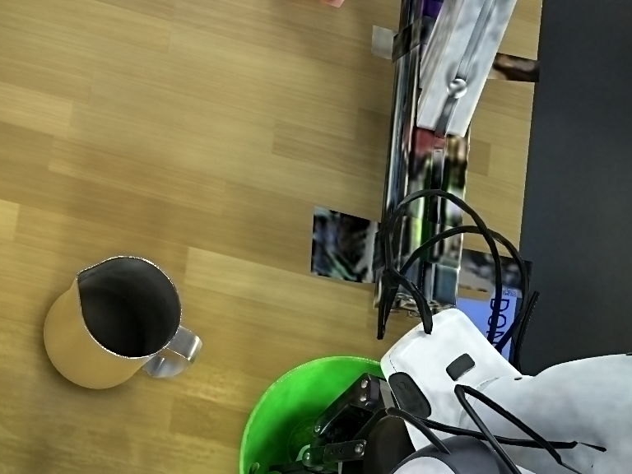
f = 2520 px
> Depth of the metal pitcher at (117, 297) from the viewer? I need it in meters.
1.67
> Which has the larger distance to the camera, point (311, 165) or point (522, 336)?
point (522, 336)
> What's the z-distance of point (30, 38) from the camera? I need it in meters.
1.71
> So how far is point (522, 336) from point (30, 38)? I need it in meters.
1.06
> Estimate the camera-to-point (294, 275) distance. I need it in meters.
1.73
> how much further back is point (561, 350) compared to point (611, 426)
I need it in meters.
1.31
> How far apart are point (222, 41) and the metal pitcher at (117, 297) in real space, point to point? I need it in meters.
0.21
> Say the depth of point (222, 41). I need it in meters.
1.76
